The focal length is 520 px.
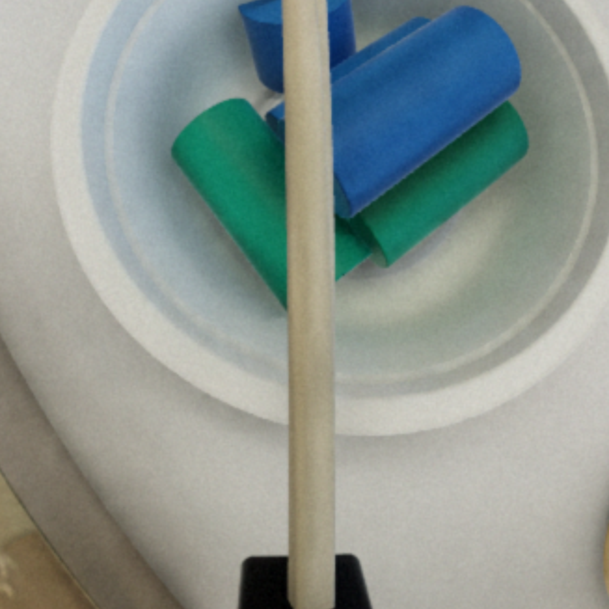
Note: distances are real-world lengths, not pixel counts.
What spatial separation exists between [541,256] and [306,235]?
10.0 centimetres

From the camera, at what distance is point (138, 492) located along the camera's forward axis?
165mm

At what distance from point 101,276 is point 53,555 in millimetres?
78

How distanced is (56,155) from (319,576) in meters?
0.104

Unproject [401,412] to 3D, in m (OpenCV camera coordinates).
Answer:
(0.021, 0.023, 0.109)

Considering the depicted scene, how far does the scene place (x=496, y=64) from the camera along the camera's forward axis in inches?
4.53

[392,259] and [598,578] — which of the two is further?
[598,578]

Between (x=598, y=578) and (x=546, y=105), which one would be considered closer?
(x=546, y=105)

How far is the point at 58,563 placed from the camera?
0.117 m

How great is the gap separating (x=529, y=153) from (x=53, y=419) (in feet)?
0.603

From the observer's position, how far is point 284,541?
0.166 metres

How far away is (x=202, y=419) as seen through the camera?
0.550ft

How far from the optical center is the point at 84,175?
11.0 cm

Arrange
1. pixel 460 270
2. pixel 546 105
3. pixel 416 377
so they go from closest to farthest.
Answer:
pixel 416 377, pixel 546 105, pixel 460 270

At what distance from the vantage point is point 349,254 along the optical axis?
0.135 m

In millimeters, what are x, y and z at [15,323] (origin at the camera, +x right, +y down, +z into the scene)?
(-102, 9, 167)

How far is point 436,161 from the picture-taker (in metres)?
0.137
